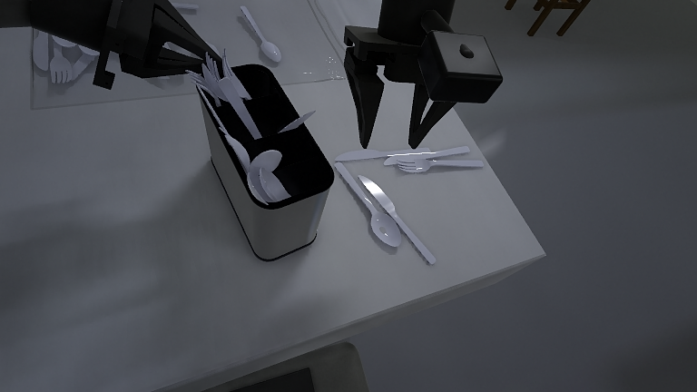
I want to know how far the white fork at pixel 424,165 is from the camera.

53.0 centimeters

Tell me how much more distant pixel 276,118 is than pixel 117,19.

13.9 centimeters

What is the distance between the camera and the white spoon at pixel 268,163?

29.9 centimeters

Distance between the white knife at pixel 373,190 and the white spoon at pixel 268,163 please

21.8 centimeters

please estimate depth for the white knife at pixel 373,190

48.9 centimeters

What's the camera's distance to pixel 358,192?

47.4 centimeters

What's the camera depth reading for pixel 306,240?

40.8 centimeters

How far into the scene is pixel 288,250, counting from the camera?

40.5 centimeters

